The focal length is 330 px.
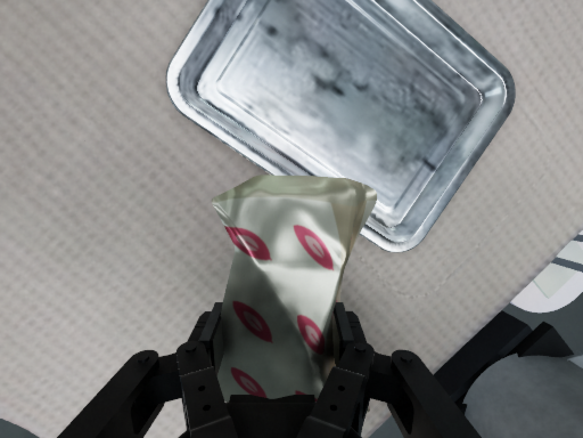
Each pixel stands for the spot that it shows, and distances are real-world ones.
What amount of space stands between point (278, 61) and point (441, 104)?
0.497ft

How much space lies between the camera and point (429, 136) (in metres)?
0.299

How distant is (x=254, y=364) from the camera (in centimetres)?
16.5

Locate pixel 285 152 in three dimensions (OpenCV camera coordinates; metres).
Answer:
(-0.005, -0.058, 0.285)

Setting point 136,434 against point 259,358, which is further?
point 259,358

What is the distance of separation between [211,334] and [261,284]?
33 millimetres

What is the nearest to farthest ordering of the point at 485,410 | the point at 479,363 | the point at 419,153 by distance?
the point at 419,153, the point at 485,410, the point at 479,363

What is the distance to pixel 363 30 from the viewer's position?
27.8cm

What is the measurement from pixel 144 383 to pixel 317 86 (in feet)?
0.811

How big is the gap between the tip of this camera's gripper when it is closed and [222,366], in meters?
0.040

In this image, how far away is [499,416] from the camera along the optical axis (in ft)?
1.023

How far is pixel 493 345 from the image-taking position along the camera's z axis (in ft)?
1.180

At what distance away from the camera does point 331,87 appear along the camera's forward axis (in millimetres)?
281

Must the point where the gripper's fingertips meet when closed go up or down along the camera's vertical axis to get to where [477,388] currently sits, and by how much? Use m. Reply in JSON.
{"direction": "down", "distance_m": 0.118}

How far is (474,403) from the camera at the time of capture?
0.335 metres

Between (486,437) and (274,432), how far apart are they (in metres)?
0.324

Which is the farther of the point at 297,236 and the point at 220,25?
the point at 220,25

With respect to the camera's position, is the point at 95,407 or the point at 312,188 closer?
the point at 95,407

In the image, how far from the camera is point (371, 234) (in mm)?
288

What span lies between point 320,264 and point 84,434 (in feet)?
0.343

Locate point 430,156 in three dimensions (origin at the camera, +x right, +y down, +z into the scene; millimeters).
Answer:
(130, -58, 303)

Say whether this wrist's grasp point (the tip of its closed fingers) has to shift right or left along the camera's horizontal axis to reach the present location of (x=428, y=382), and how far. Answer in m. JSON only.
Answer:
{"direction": "right", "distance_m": 0.059}

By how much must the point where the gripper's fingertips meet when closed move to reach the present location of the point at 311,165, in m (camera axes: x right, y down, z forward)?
(0.025, -0.104, 0.104)

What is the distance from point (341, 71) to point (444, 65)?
0.315ft

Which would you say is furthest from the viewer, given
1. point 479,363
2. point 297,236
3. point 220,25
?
point 479,363

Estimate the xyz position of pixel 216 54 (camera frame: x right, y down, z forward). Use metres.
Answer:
(-0.061, -0.134, 0.266)

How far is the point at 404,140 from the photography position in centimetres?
29.7
